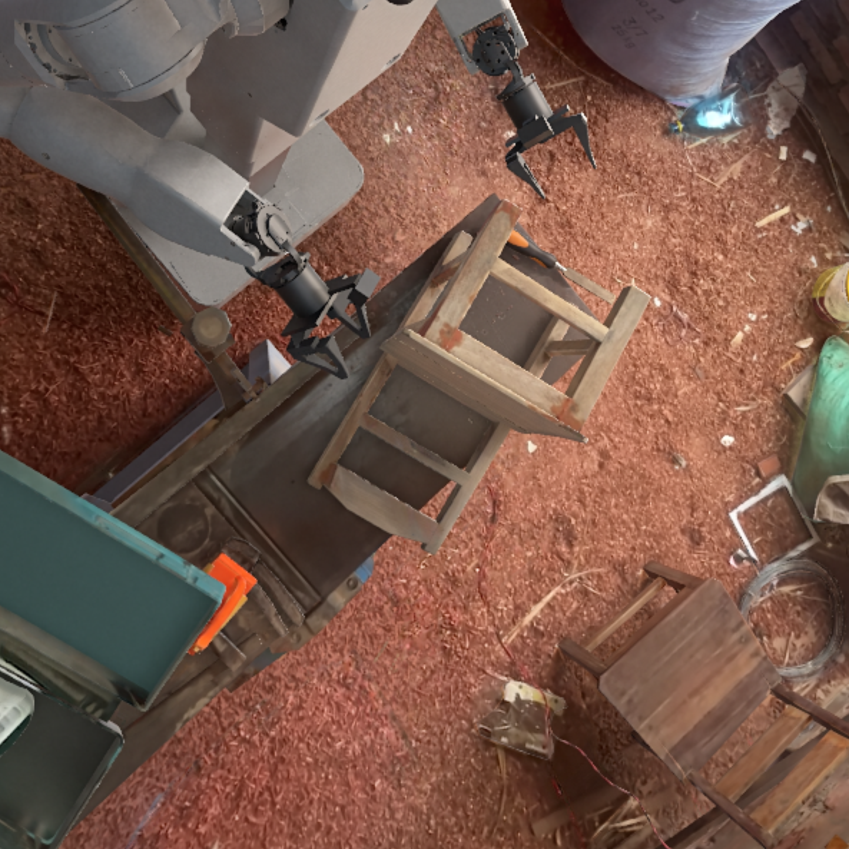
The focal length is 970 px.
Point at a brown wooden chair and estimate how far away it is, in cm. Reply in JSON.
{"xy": [680, 707], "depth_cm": 230.9}
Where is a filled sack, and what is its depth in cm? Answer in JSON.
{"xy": [655, 26], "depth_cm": 234.1}
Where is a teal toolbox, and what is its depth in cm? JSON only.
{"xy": [35, 549], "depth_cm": 140.1}
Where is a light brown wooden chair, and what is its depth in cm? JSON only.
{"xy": [455, 368], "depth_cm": 141.0}
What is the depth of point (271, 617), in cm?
156.8
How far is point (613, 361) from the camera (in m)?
1.443
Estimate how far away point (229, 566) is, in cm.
153.5
